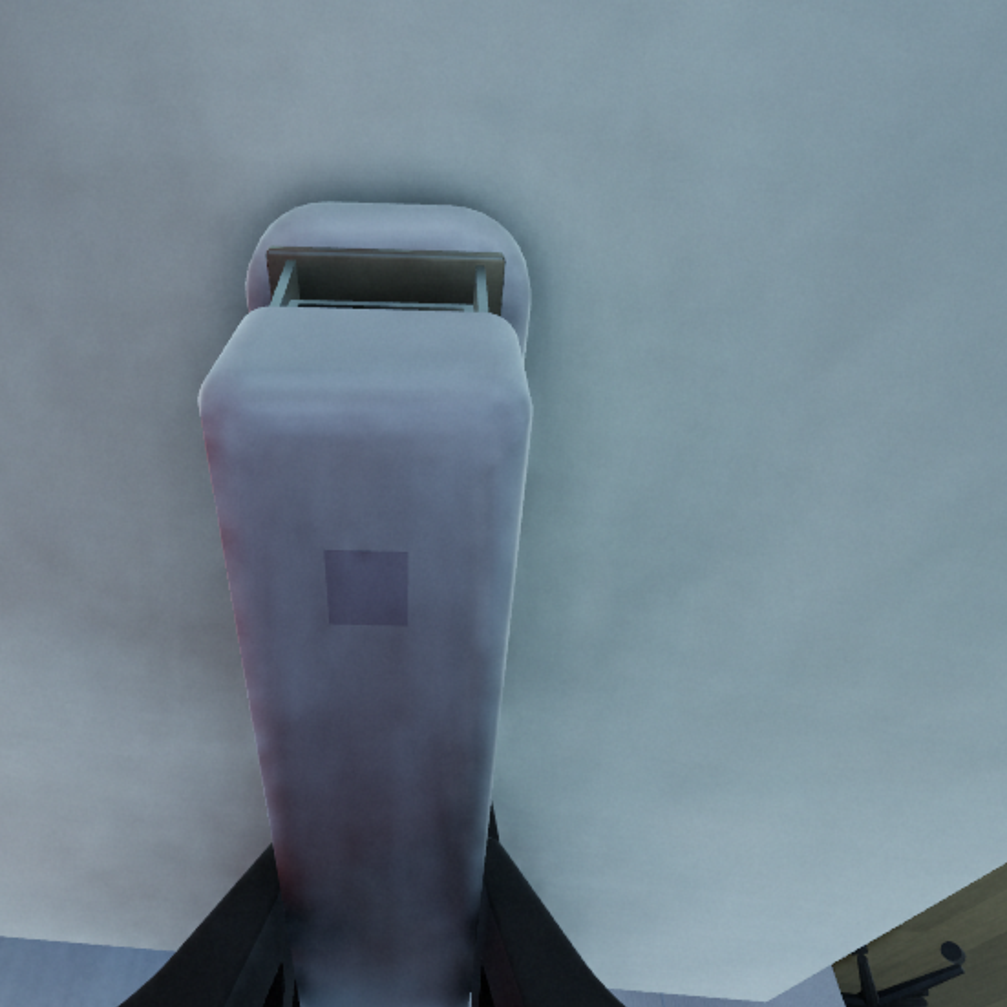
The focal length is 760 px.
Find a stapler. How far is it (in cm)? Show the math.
Location: (379, 614)
Edge pixels: (237, 638), (507, 644)
Size in the image = √((507 − 237)² + (644 − 638)²) = 270 px
Actual size ≈ 2.1 cm
Depth = focal length × actual size ÷ size in the image = 760 × 2.1 ÷ 270 = 5.9 cm
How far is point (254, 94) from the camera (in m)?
0.065
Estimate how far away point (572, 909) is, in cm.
18.5
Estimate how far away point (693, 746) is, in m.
0.136
